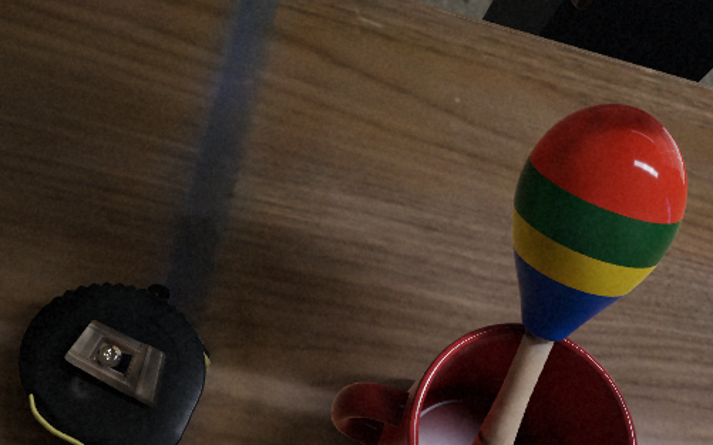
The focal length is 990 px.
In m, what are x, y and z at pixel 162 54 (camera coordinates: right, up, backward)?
(-0.092, 0.080, -0.474)

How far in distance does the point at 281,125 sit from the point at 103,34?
94 mm

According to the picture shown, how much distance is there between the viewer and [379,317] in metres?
0.45

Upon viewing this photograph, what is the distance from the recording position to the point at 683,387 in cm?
46.6

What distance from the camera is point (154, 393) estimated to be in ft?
1.25

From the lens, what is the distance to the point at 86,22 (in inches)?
18.59

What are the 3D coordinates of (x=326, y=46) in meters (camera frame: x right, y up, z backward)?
(-0.015, 0.089, -0.495)

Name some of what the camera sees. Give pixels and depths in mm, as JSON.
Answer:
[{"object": "black tape measure", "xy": [131, 395], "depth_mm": 378}]

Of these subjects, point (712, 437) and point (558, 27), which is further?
point (558, 27)

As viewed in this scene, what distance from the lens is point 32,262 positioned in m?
0.42

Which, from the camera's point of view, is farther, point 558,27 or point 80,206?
point 558,27

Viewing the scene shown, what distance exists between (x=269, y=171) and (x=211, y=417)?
0.12 m

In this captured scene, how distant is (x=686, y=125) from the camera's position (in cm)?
52.4

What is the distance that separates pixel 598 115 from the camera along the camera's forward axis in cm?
32.6

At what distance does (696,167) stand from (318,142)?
0.20 meters

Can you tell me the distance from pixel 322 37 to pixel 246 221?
0.11 metres

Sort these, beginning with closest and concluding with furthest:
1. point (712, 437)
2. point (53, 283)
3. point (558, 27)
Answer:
1. point (53, 283)
2. point (712, 437)
3. point (558, 27)

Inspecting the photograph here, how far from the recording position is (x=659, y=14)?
2.336 ft
